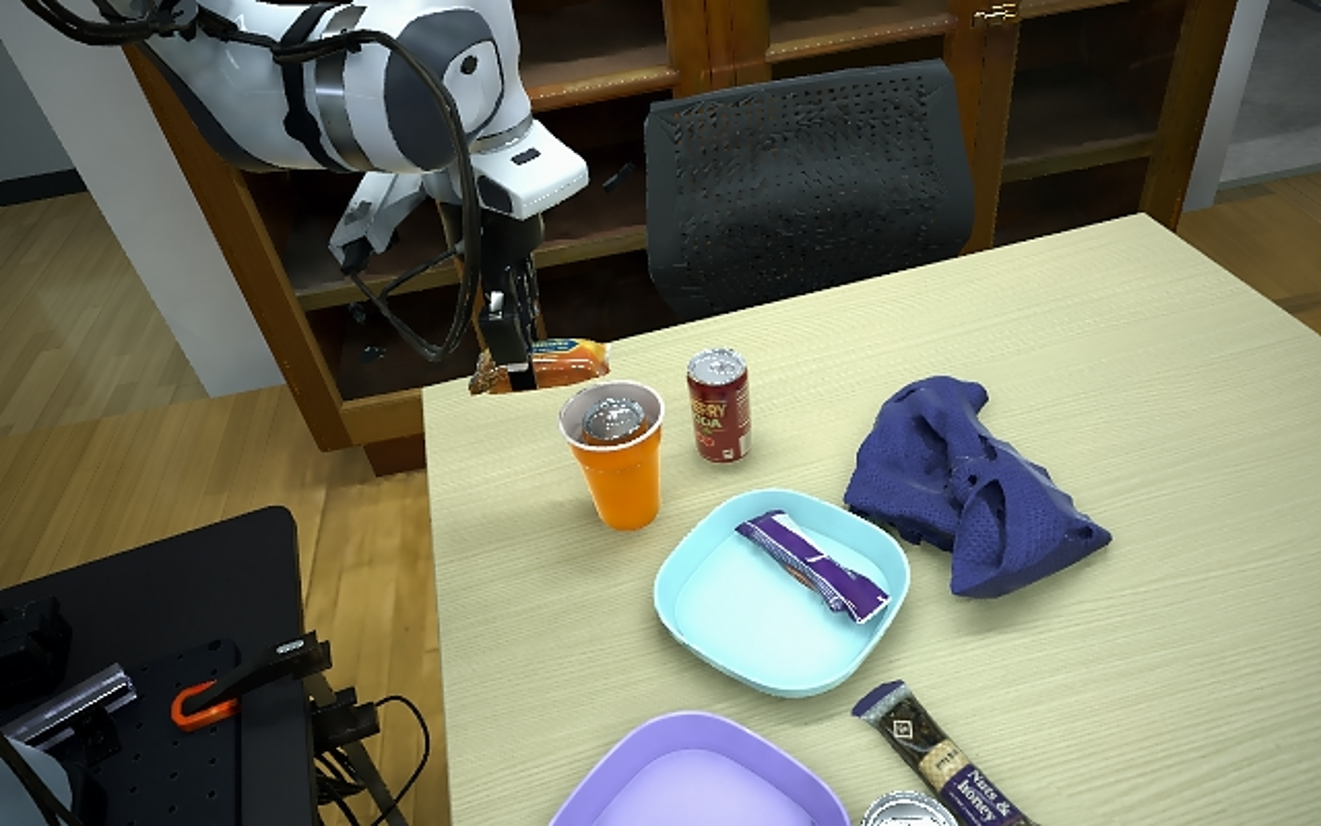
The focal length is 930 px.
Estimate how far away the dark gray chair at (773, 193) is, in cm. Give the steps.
True size ≈ 44.6 cm
Opposite edges: (646, 216), (967, 158)
Size in the image = √((967 − 646)² + (216 − 158)²) = 326 px
Distance = focal length × true size ÷ size in the image = 930 × 44.6 ÷ 326 = 127.2 cm
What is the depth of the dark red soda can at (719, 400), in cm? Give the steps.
True size ≈ 11.0 cm
Opposite edges: (715, 349), (724, 464)
Size in the image = √((724 − 715)² + (464 − 349)²) = 115 px
Distance = focal length × true size ÷ size in the image = 930 × 11.0 ÷ 115 = 89.0 cm
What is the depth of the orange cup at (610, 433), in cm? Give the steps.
True size ≈ 13.5 cm
Opposite edges: (610, 379), (610, 528)
Size in the image = 528 − 379 = 149 px
Distance = focal length × true size ÷ size in the image = 930 × 13.5 ÷ 149 = 84.3 cm
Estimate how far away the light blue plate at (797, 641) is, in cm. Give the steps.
True size ≈ 18.7 cm
Opposite edges: (683, 541), (881, 640)
Size in the image = √((881 − 683)² + (640 − 541)²) = 221 px
Distance = focal length × true size ÷ size in the image = 930 × 18.7 ÷ 221 = 78.7 cm
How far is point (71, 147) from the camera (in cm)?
191.8
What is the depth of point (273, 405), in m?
2.293
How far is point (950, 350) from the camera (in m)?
1.002
